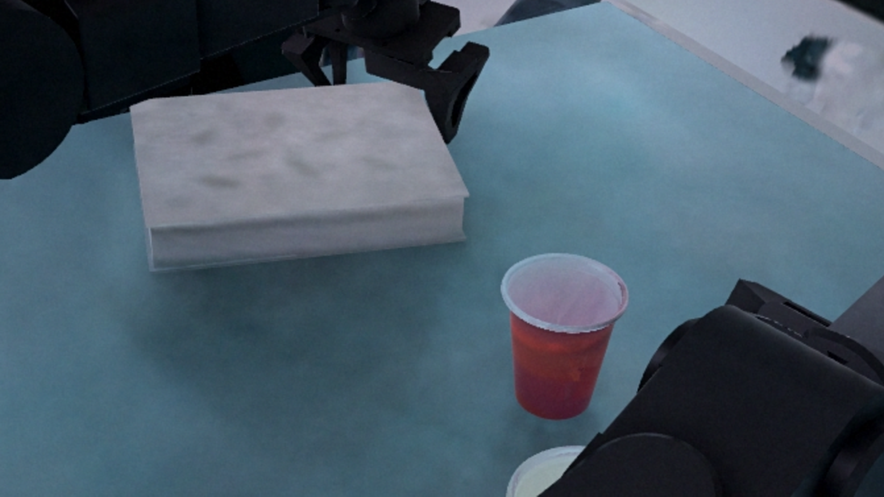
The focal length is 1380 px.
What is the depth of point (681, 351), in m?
0.42
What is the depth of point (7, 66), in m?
0.73
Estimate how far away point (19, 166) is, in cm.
76.2
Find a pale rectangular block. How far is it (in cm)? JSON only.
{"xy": [285, 203], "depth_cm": 93.1}
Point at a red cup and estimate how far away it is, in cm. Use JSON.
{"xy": [563, 309], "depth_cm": 84.5}
